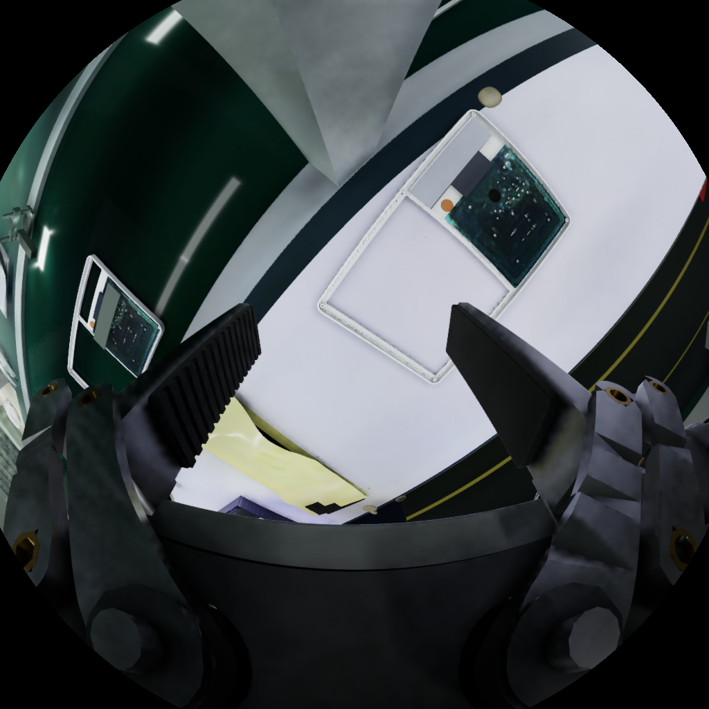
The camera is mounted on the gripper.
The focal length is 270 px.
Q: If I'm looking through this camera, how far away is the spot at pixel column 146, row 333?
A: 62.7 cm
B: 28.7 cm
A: B
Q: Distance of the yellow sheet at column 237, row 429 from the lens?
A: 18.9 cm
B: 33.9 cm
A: B
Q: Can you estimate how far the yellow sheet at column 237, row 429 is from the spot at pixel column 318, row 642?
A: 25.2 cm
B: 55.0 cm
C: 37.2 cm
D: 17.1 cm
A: C
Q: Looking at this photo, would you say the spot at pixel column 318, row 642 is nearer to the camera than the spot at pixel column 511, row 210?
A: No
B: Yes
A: B
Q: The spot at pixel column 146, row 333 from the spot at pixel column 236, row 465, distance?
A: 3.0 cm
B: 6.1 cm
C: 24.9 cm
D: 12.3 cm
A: C
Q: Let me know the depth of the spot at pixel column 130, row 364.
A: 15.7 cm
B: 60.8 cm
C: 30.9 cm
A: C
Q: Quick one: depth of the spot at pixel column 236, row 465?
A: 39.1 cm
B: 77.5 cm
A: A
